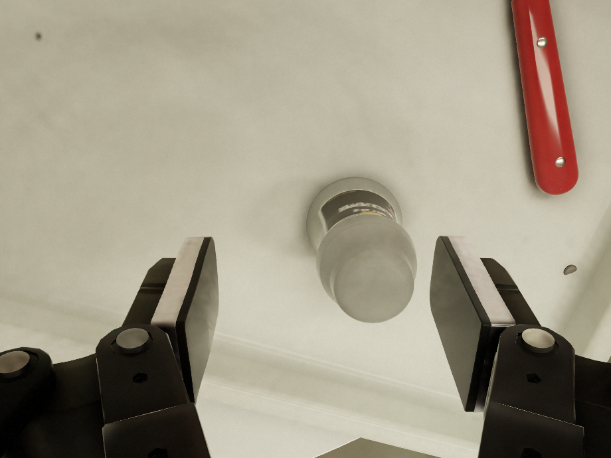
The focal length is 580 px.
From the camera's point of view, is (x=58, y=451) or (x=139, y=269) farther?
(x=139, y=269)

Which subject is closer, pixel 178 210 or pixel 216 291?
pixel 216 291

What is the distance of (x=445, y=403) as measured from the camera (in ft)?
0.985

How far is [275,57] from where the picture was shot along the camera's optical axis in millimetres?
241

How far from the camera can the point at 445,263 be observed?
0.129 metres

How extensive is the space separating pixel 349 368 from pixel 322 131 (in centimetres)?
12.2

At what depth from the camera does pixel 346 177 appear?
260 millimetres

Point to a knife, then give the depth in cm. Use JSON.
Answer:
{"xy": [546, 126], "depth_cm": 24.3}

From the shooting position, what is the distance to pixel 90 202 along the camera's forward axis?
0.855 feet

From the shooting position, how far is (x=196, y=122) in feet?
0.819

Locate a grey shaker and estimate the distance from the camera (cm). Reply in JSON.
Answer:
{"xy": [358, 210], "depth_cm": 22.9}

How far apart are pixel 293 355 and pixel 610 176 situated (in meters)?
0.170

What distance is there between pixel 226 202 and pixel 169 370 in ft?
0.572

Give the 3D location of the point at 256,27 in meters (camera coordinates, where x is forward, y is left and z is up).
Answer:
(0.237, 0.020, 0.082)

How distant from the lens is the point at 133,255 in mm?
270

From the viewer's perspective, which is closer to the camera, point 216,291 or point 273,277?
point 216,291

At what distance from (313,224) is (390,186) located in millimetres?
39

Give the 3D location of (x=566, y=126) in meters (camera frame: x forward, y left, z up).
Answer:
(0.244, -0.109, 0.043)

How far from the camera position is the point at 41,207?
0.261 meters
